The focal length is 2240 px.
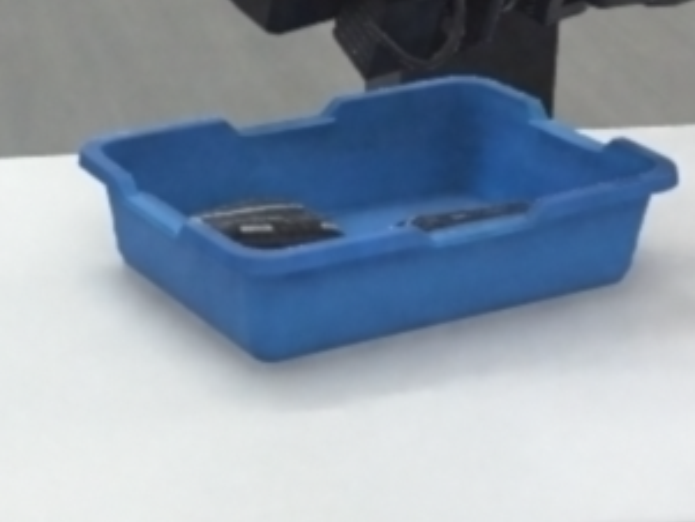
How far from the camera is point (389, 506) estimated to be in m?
1.15

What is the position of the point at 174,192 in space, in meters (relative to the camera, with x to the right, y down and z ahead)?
(-0.113, -0.044, 1.457)

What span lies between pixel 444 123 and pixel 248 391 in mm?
360

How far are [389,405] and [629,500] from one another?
16.0cm

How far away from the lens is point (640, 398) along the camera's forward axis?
4.181 feet

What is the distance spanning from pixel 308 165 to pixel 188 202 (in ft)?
0.31

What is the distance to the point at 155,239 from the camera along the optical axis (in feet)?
4.49

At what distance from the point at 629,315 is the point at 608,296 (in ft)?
0.10

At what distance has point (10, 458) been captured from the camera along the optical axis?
1186 millimetres

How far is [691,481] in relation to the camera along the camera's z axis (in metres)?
1.18

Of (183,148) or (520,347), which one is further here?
(183,148)

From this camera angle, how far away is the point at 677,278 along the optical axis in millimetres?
1441

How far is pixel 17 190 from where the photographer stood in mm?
1566

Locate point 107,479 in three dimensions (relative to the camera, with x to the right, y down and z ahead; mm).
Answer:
(-125, 113, 1167)

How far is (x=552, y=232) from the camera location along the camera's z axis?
1.37 meters

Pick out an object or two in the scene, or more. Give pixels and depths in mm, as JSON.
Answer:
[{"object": "blue bin", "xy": [481, 142], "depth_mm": 1555}]

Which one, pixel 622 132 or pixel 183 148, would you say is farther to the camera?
pixel 622 132
